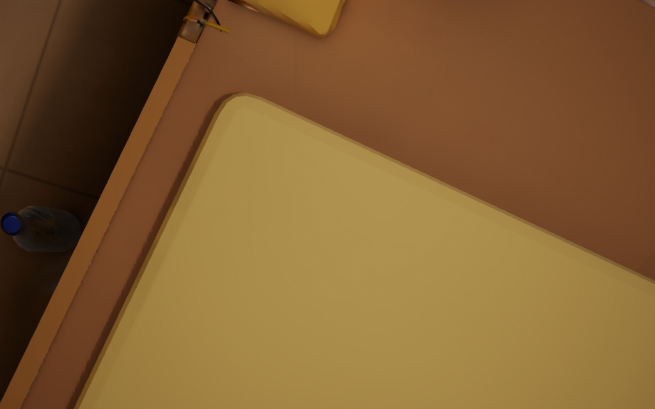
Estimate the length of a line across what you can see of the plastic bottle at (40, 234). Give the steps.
Physical span ≈ 8.1 cm
Edges: (40, 206), (40, 251)
Apparent span = 251 - 206 = 45 px
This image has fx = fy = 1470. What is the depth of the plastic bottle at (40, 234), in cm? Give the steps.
Depth = focal length · physical span / apparent span = 1470 · 8.1 / 45 = 264.6 cm
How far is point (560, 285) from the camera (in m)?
2.06
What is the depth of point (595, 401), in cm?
204.3
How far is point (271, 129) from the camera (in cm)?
205.2
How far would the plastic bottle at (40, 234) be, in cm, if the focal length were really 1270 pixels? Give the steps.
Depth = focal length · physical span / apparent span = 1270 · 8.1 / 45 = 228.6 cm
